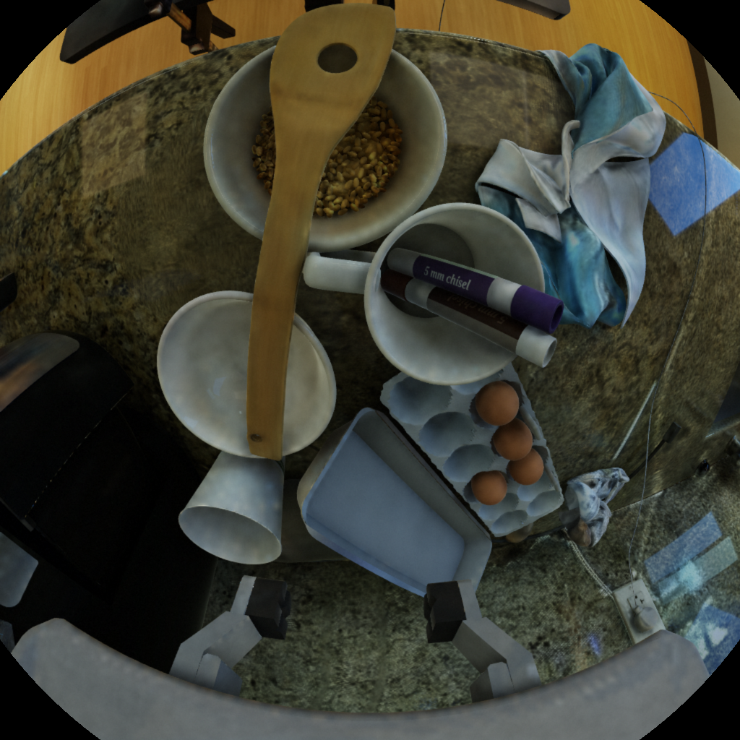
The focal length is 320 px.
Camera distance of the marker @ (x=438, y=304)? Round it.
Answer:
about 7in
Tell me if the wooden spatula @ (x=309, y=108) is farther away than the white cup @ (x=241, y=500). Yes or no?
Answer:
no
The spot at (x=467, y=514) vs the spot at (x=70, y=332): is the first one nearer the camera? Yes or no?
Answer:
no
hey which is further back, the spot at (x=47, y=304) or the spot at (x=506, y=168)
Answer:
the spot at (x=47, y=304)
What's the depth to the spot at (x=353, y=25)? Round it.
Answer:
about 4in
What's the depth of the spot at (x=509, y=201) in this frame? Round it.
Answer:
about 8in
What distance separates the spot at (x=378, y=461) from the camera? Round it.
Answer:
about 11in
